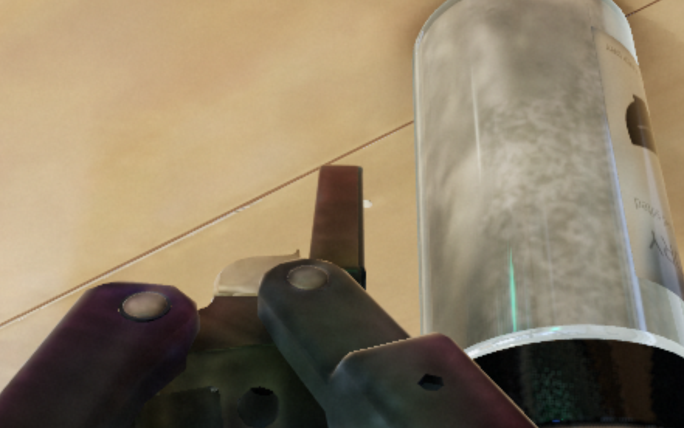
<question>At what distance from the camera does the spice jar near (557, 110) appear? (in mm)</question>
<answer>165</answer>
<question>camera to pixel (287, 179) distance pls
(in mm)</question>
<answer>239</answer>
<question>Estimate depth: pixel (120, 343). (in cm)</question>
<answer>10.9</answer>
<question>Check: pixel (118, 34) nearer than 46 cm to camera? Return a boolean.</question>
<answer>true</answer>
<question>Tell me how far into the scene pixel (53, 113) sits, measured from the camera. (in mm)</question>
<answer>222</answer>
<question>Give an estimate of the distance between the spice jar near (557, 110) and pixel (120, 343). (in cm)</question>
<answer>8.6</answer>
